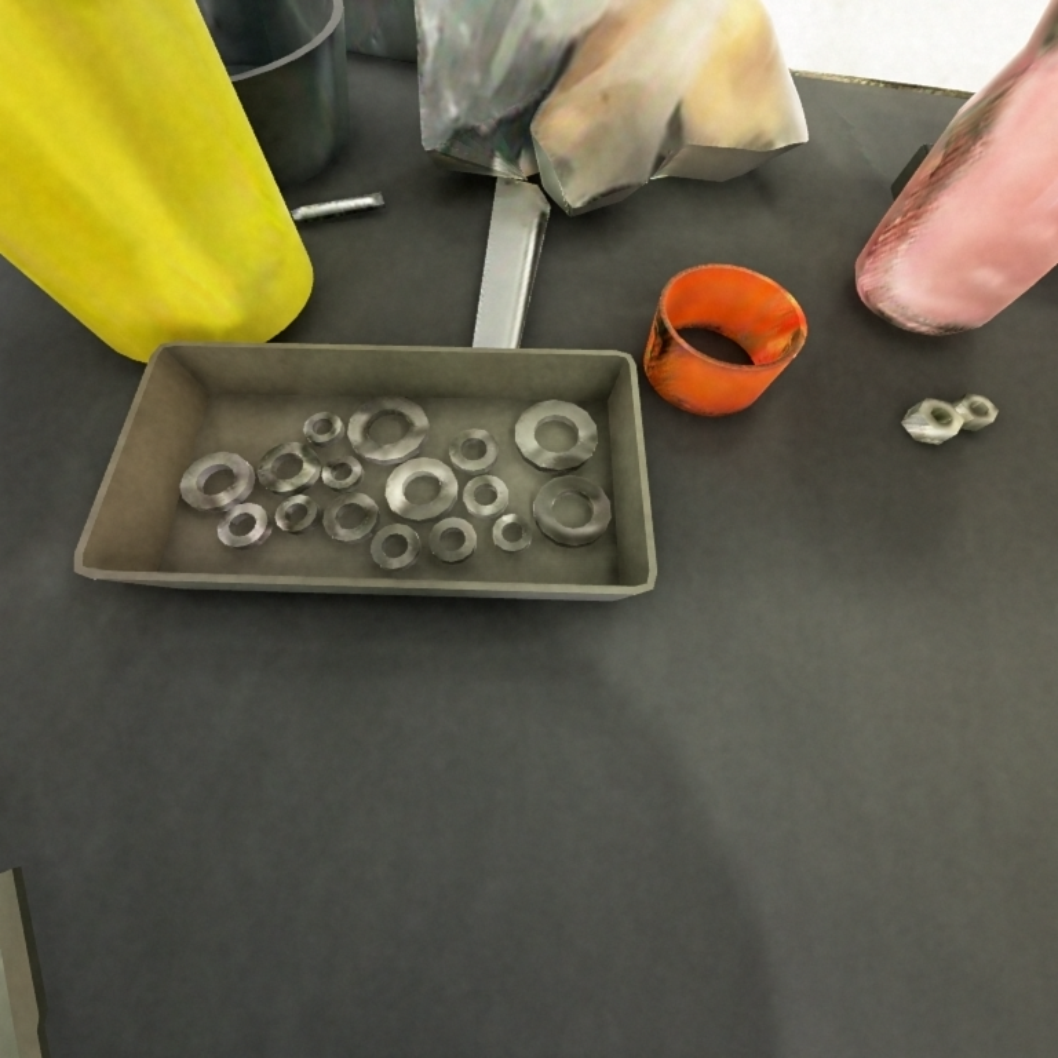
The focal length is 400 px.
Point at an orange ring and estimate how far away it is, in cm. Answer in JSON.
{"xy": [707, 301], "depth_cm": 16.1}
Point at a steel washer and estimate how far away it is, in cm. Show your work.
Location: (436, 531)
Edges: (428, 541), (476, 541)
Size in the image = 476 - 428 = 48 px
Physical size ≈ 1.4 cm
Depth = focal length × physical size / size in the image = 400 × 1.4 / 48 = 11.7 cm
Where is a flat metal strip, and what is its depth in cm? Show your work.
Location: (513, 254)
Edges: (485, 261), (537, 268)
Size in the image = √((537 - 485)² + (268 - 261)²) = 52 px
Physical size ≈ 2.3 cm
Depth = focal length × physical size / size in the image = 400 × 2.3 / 52 = 17.7 cm
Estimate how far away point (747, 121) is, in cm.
17.8
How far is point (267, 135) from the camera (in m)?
0.171
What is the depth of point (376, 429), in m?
0.136
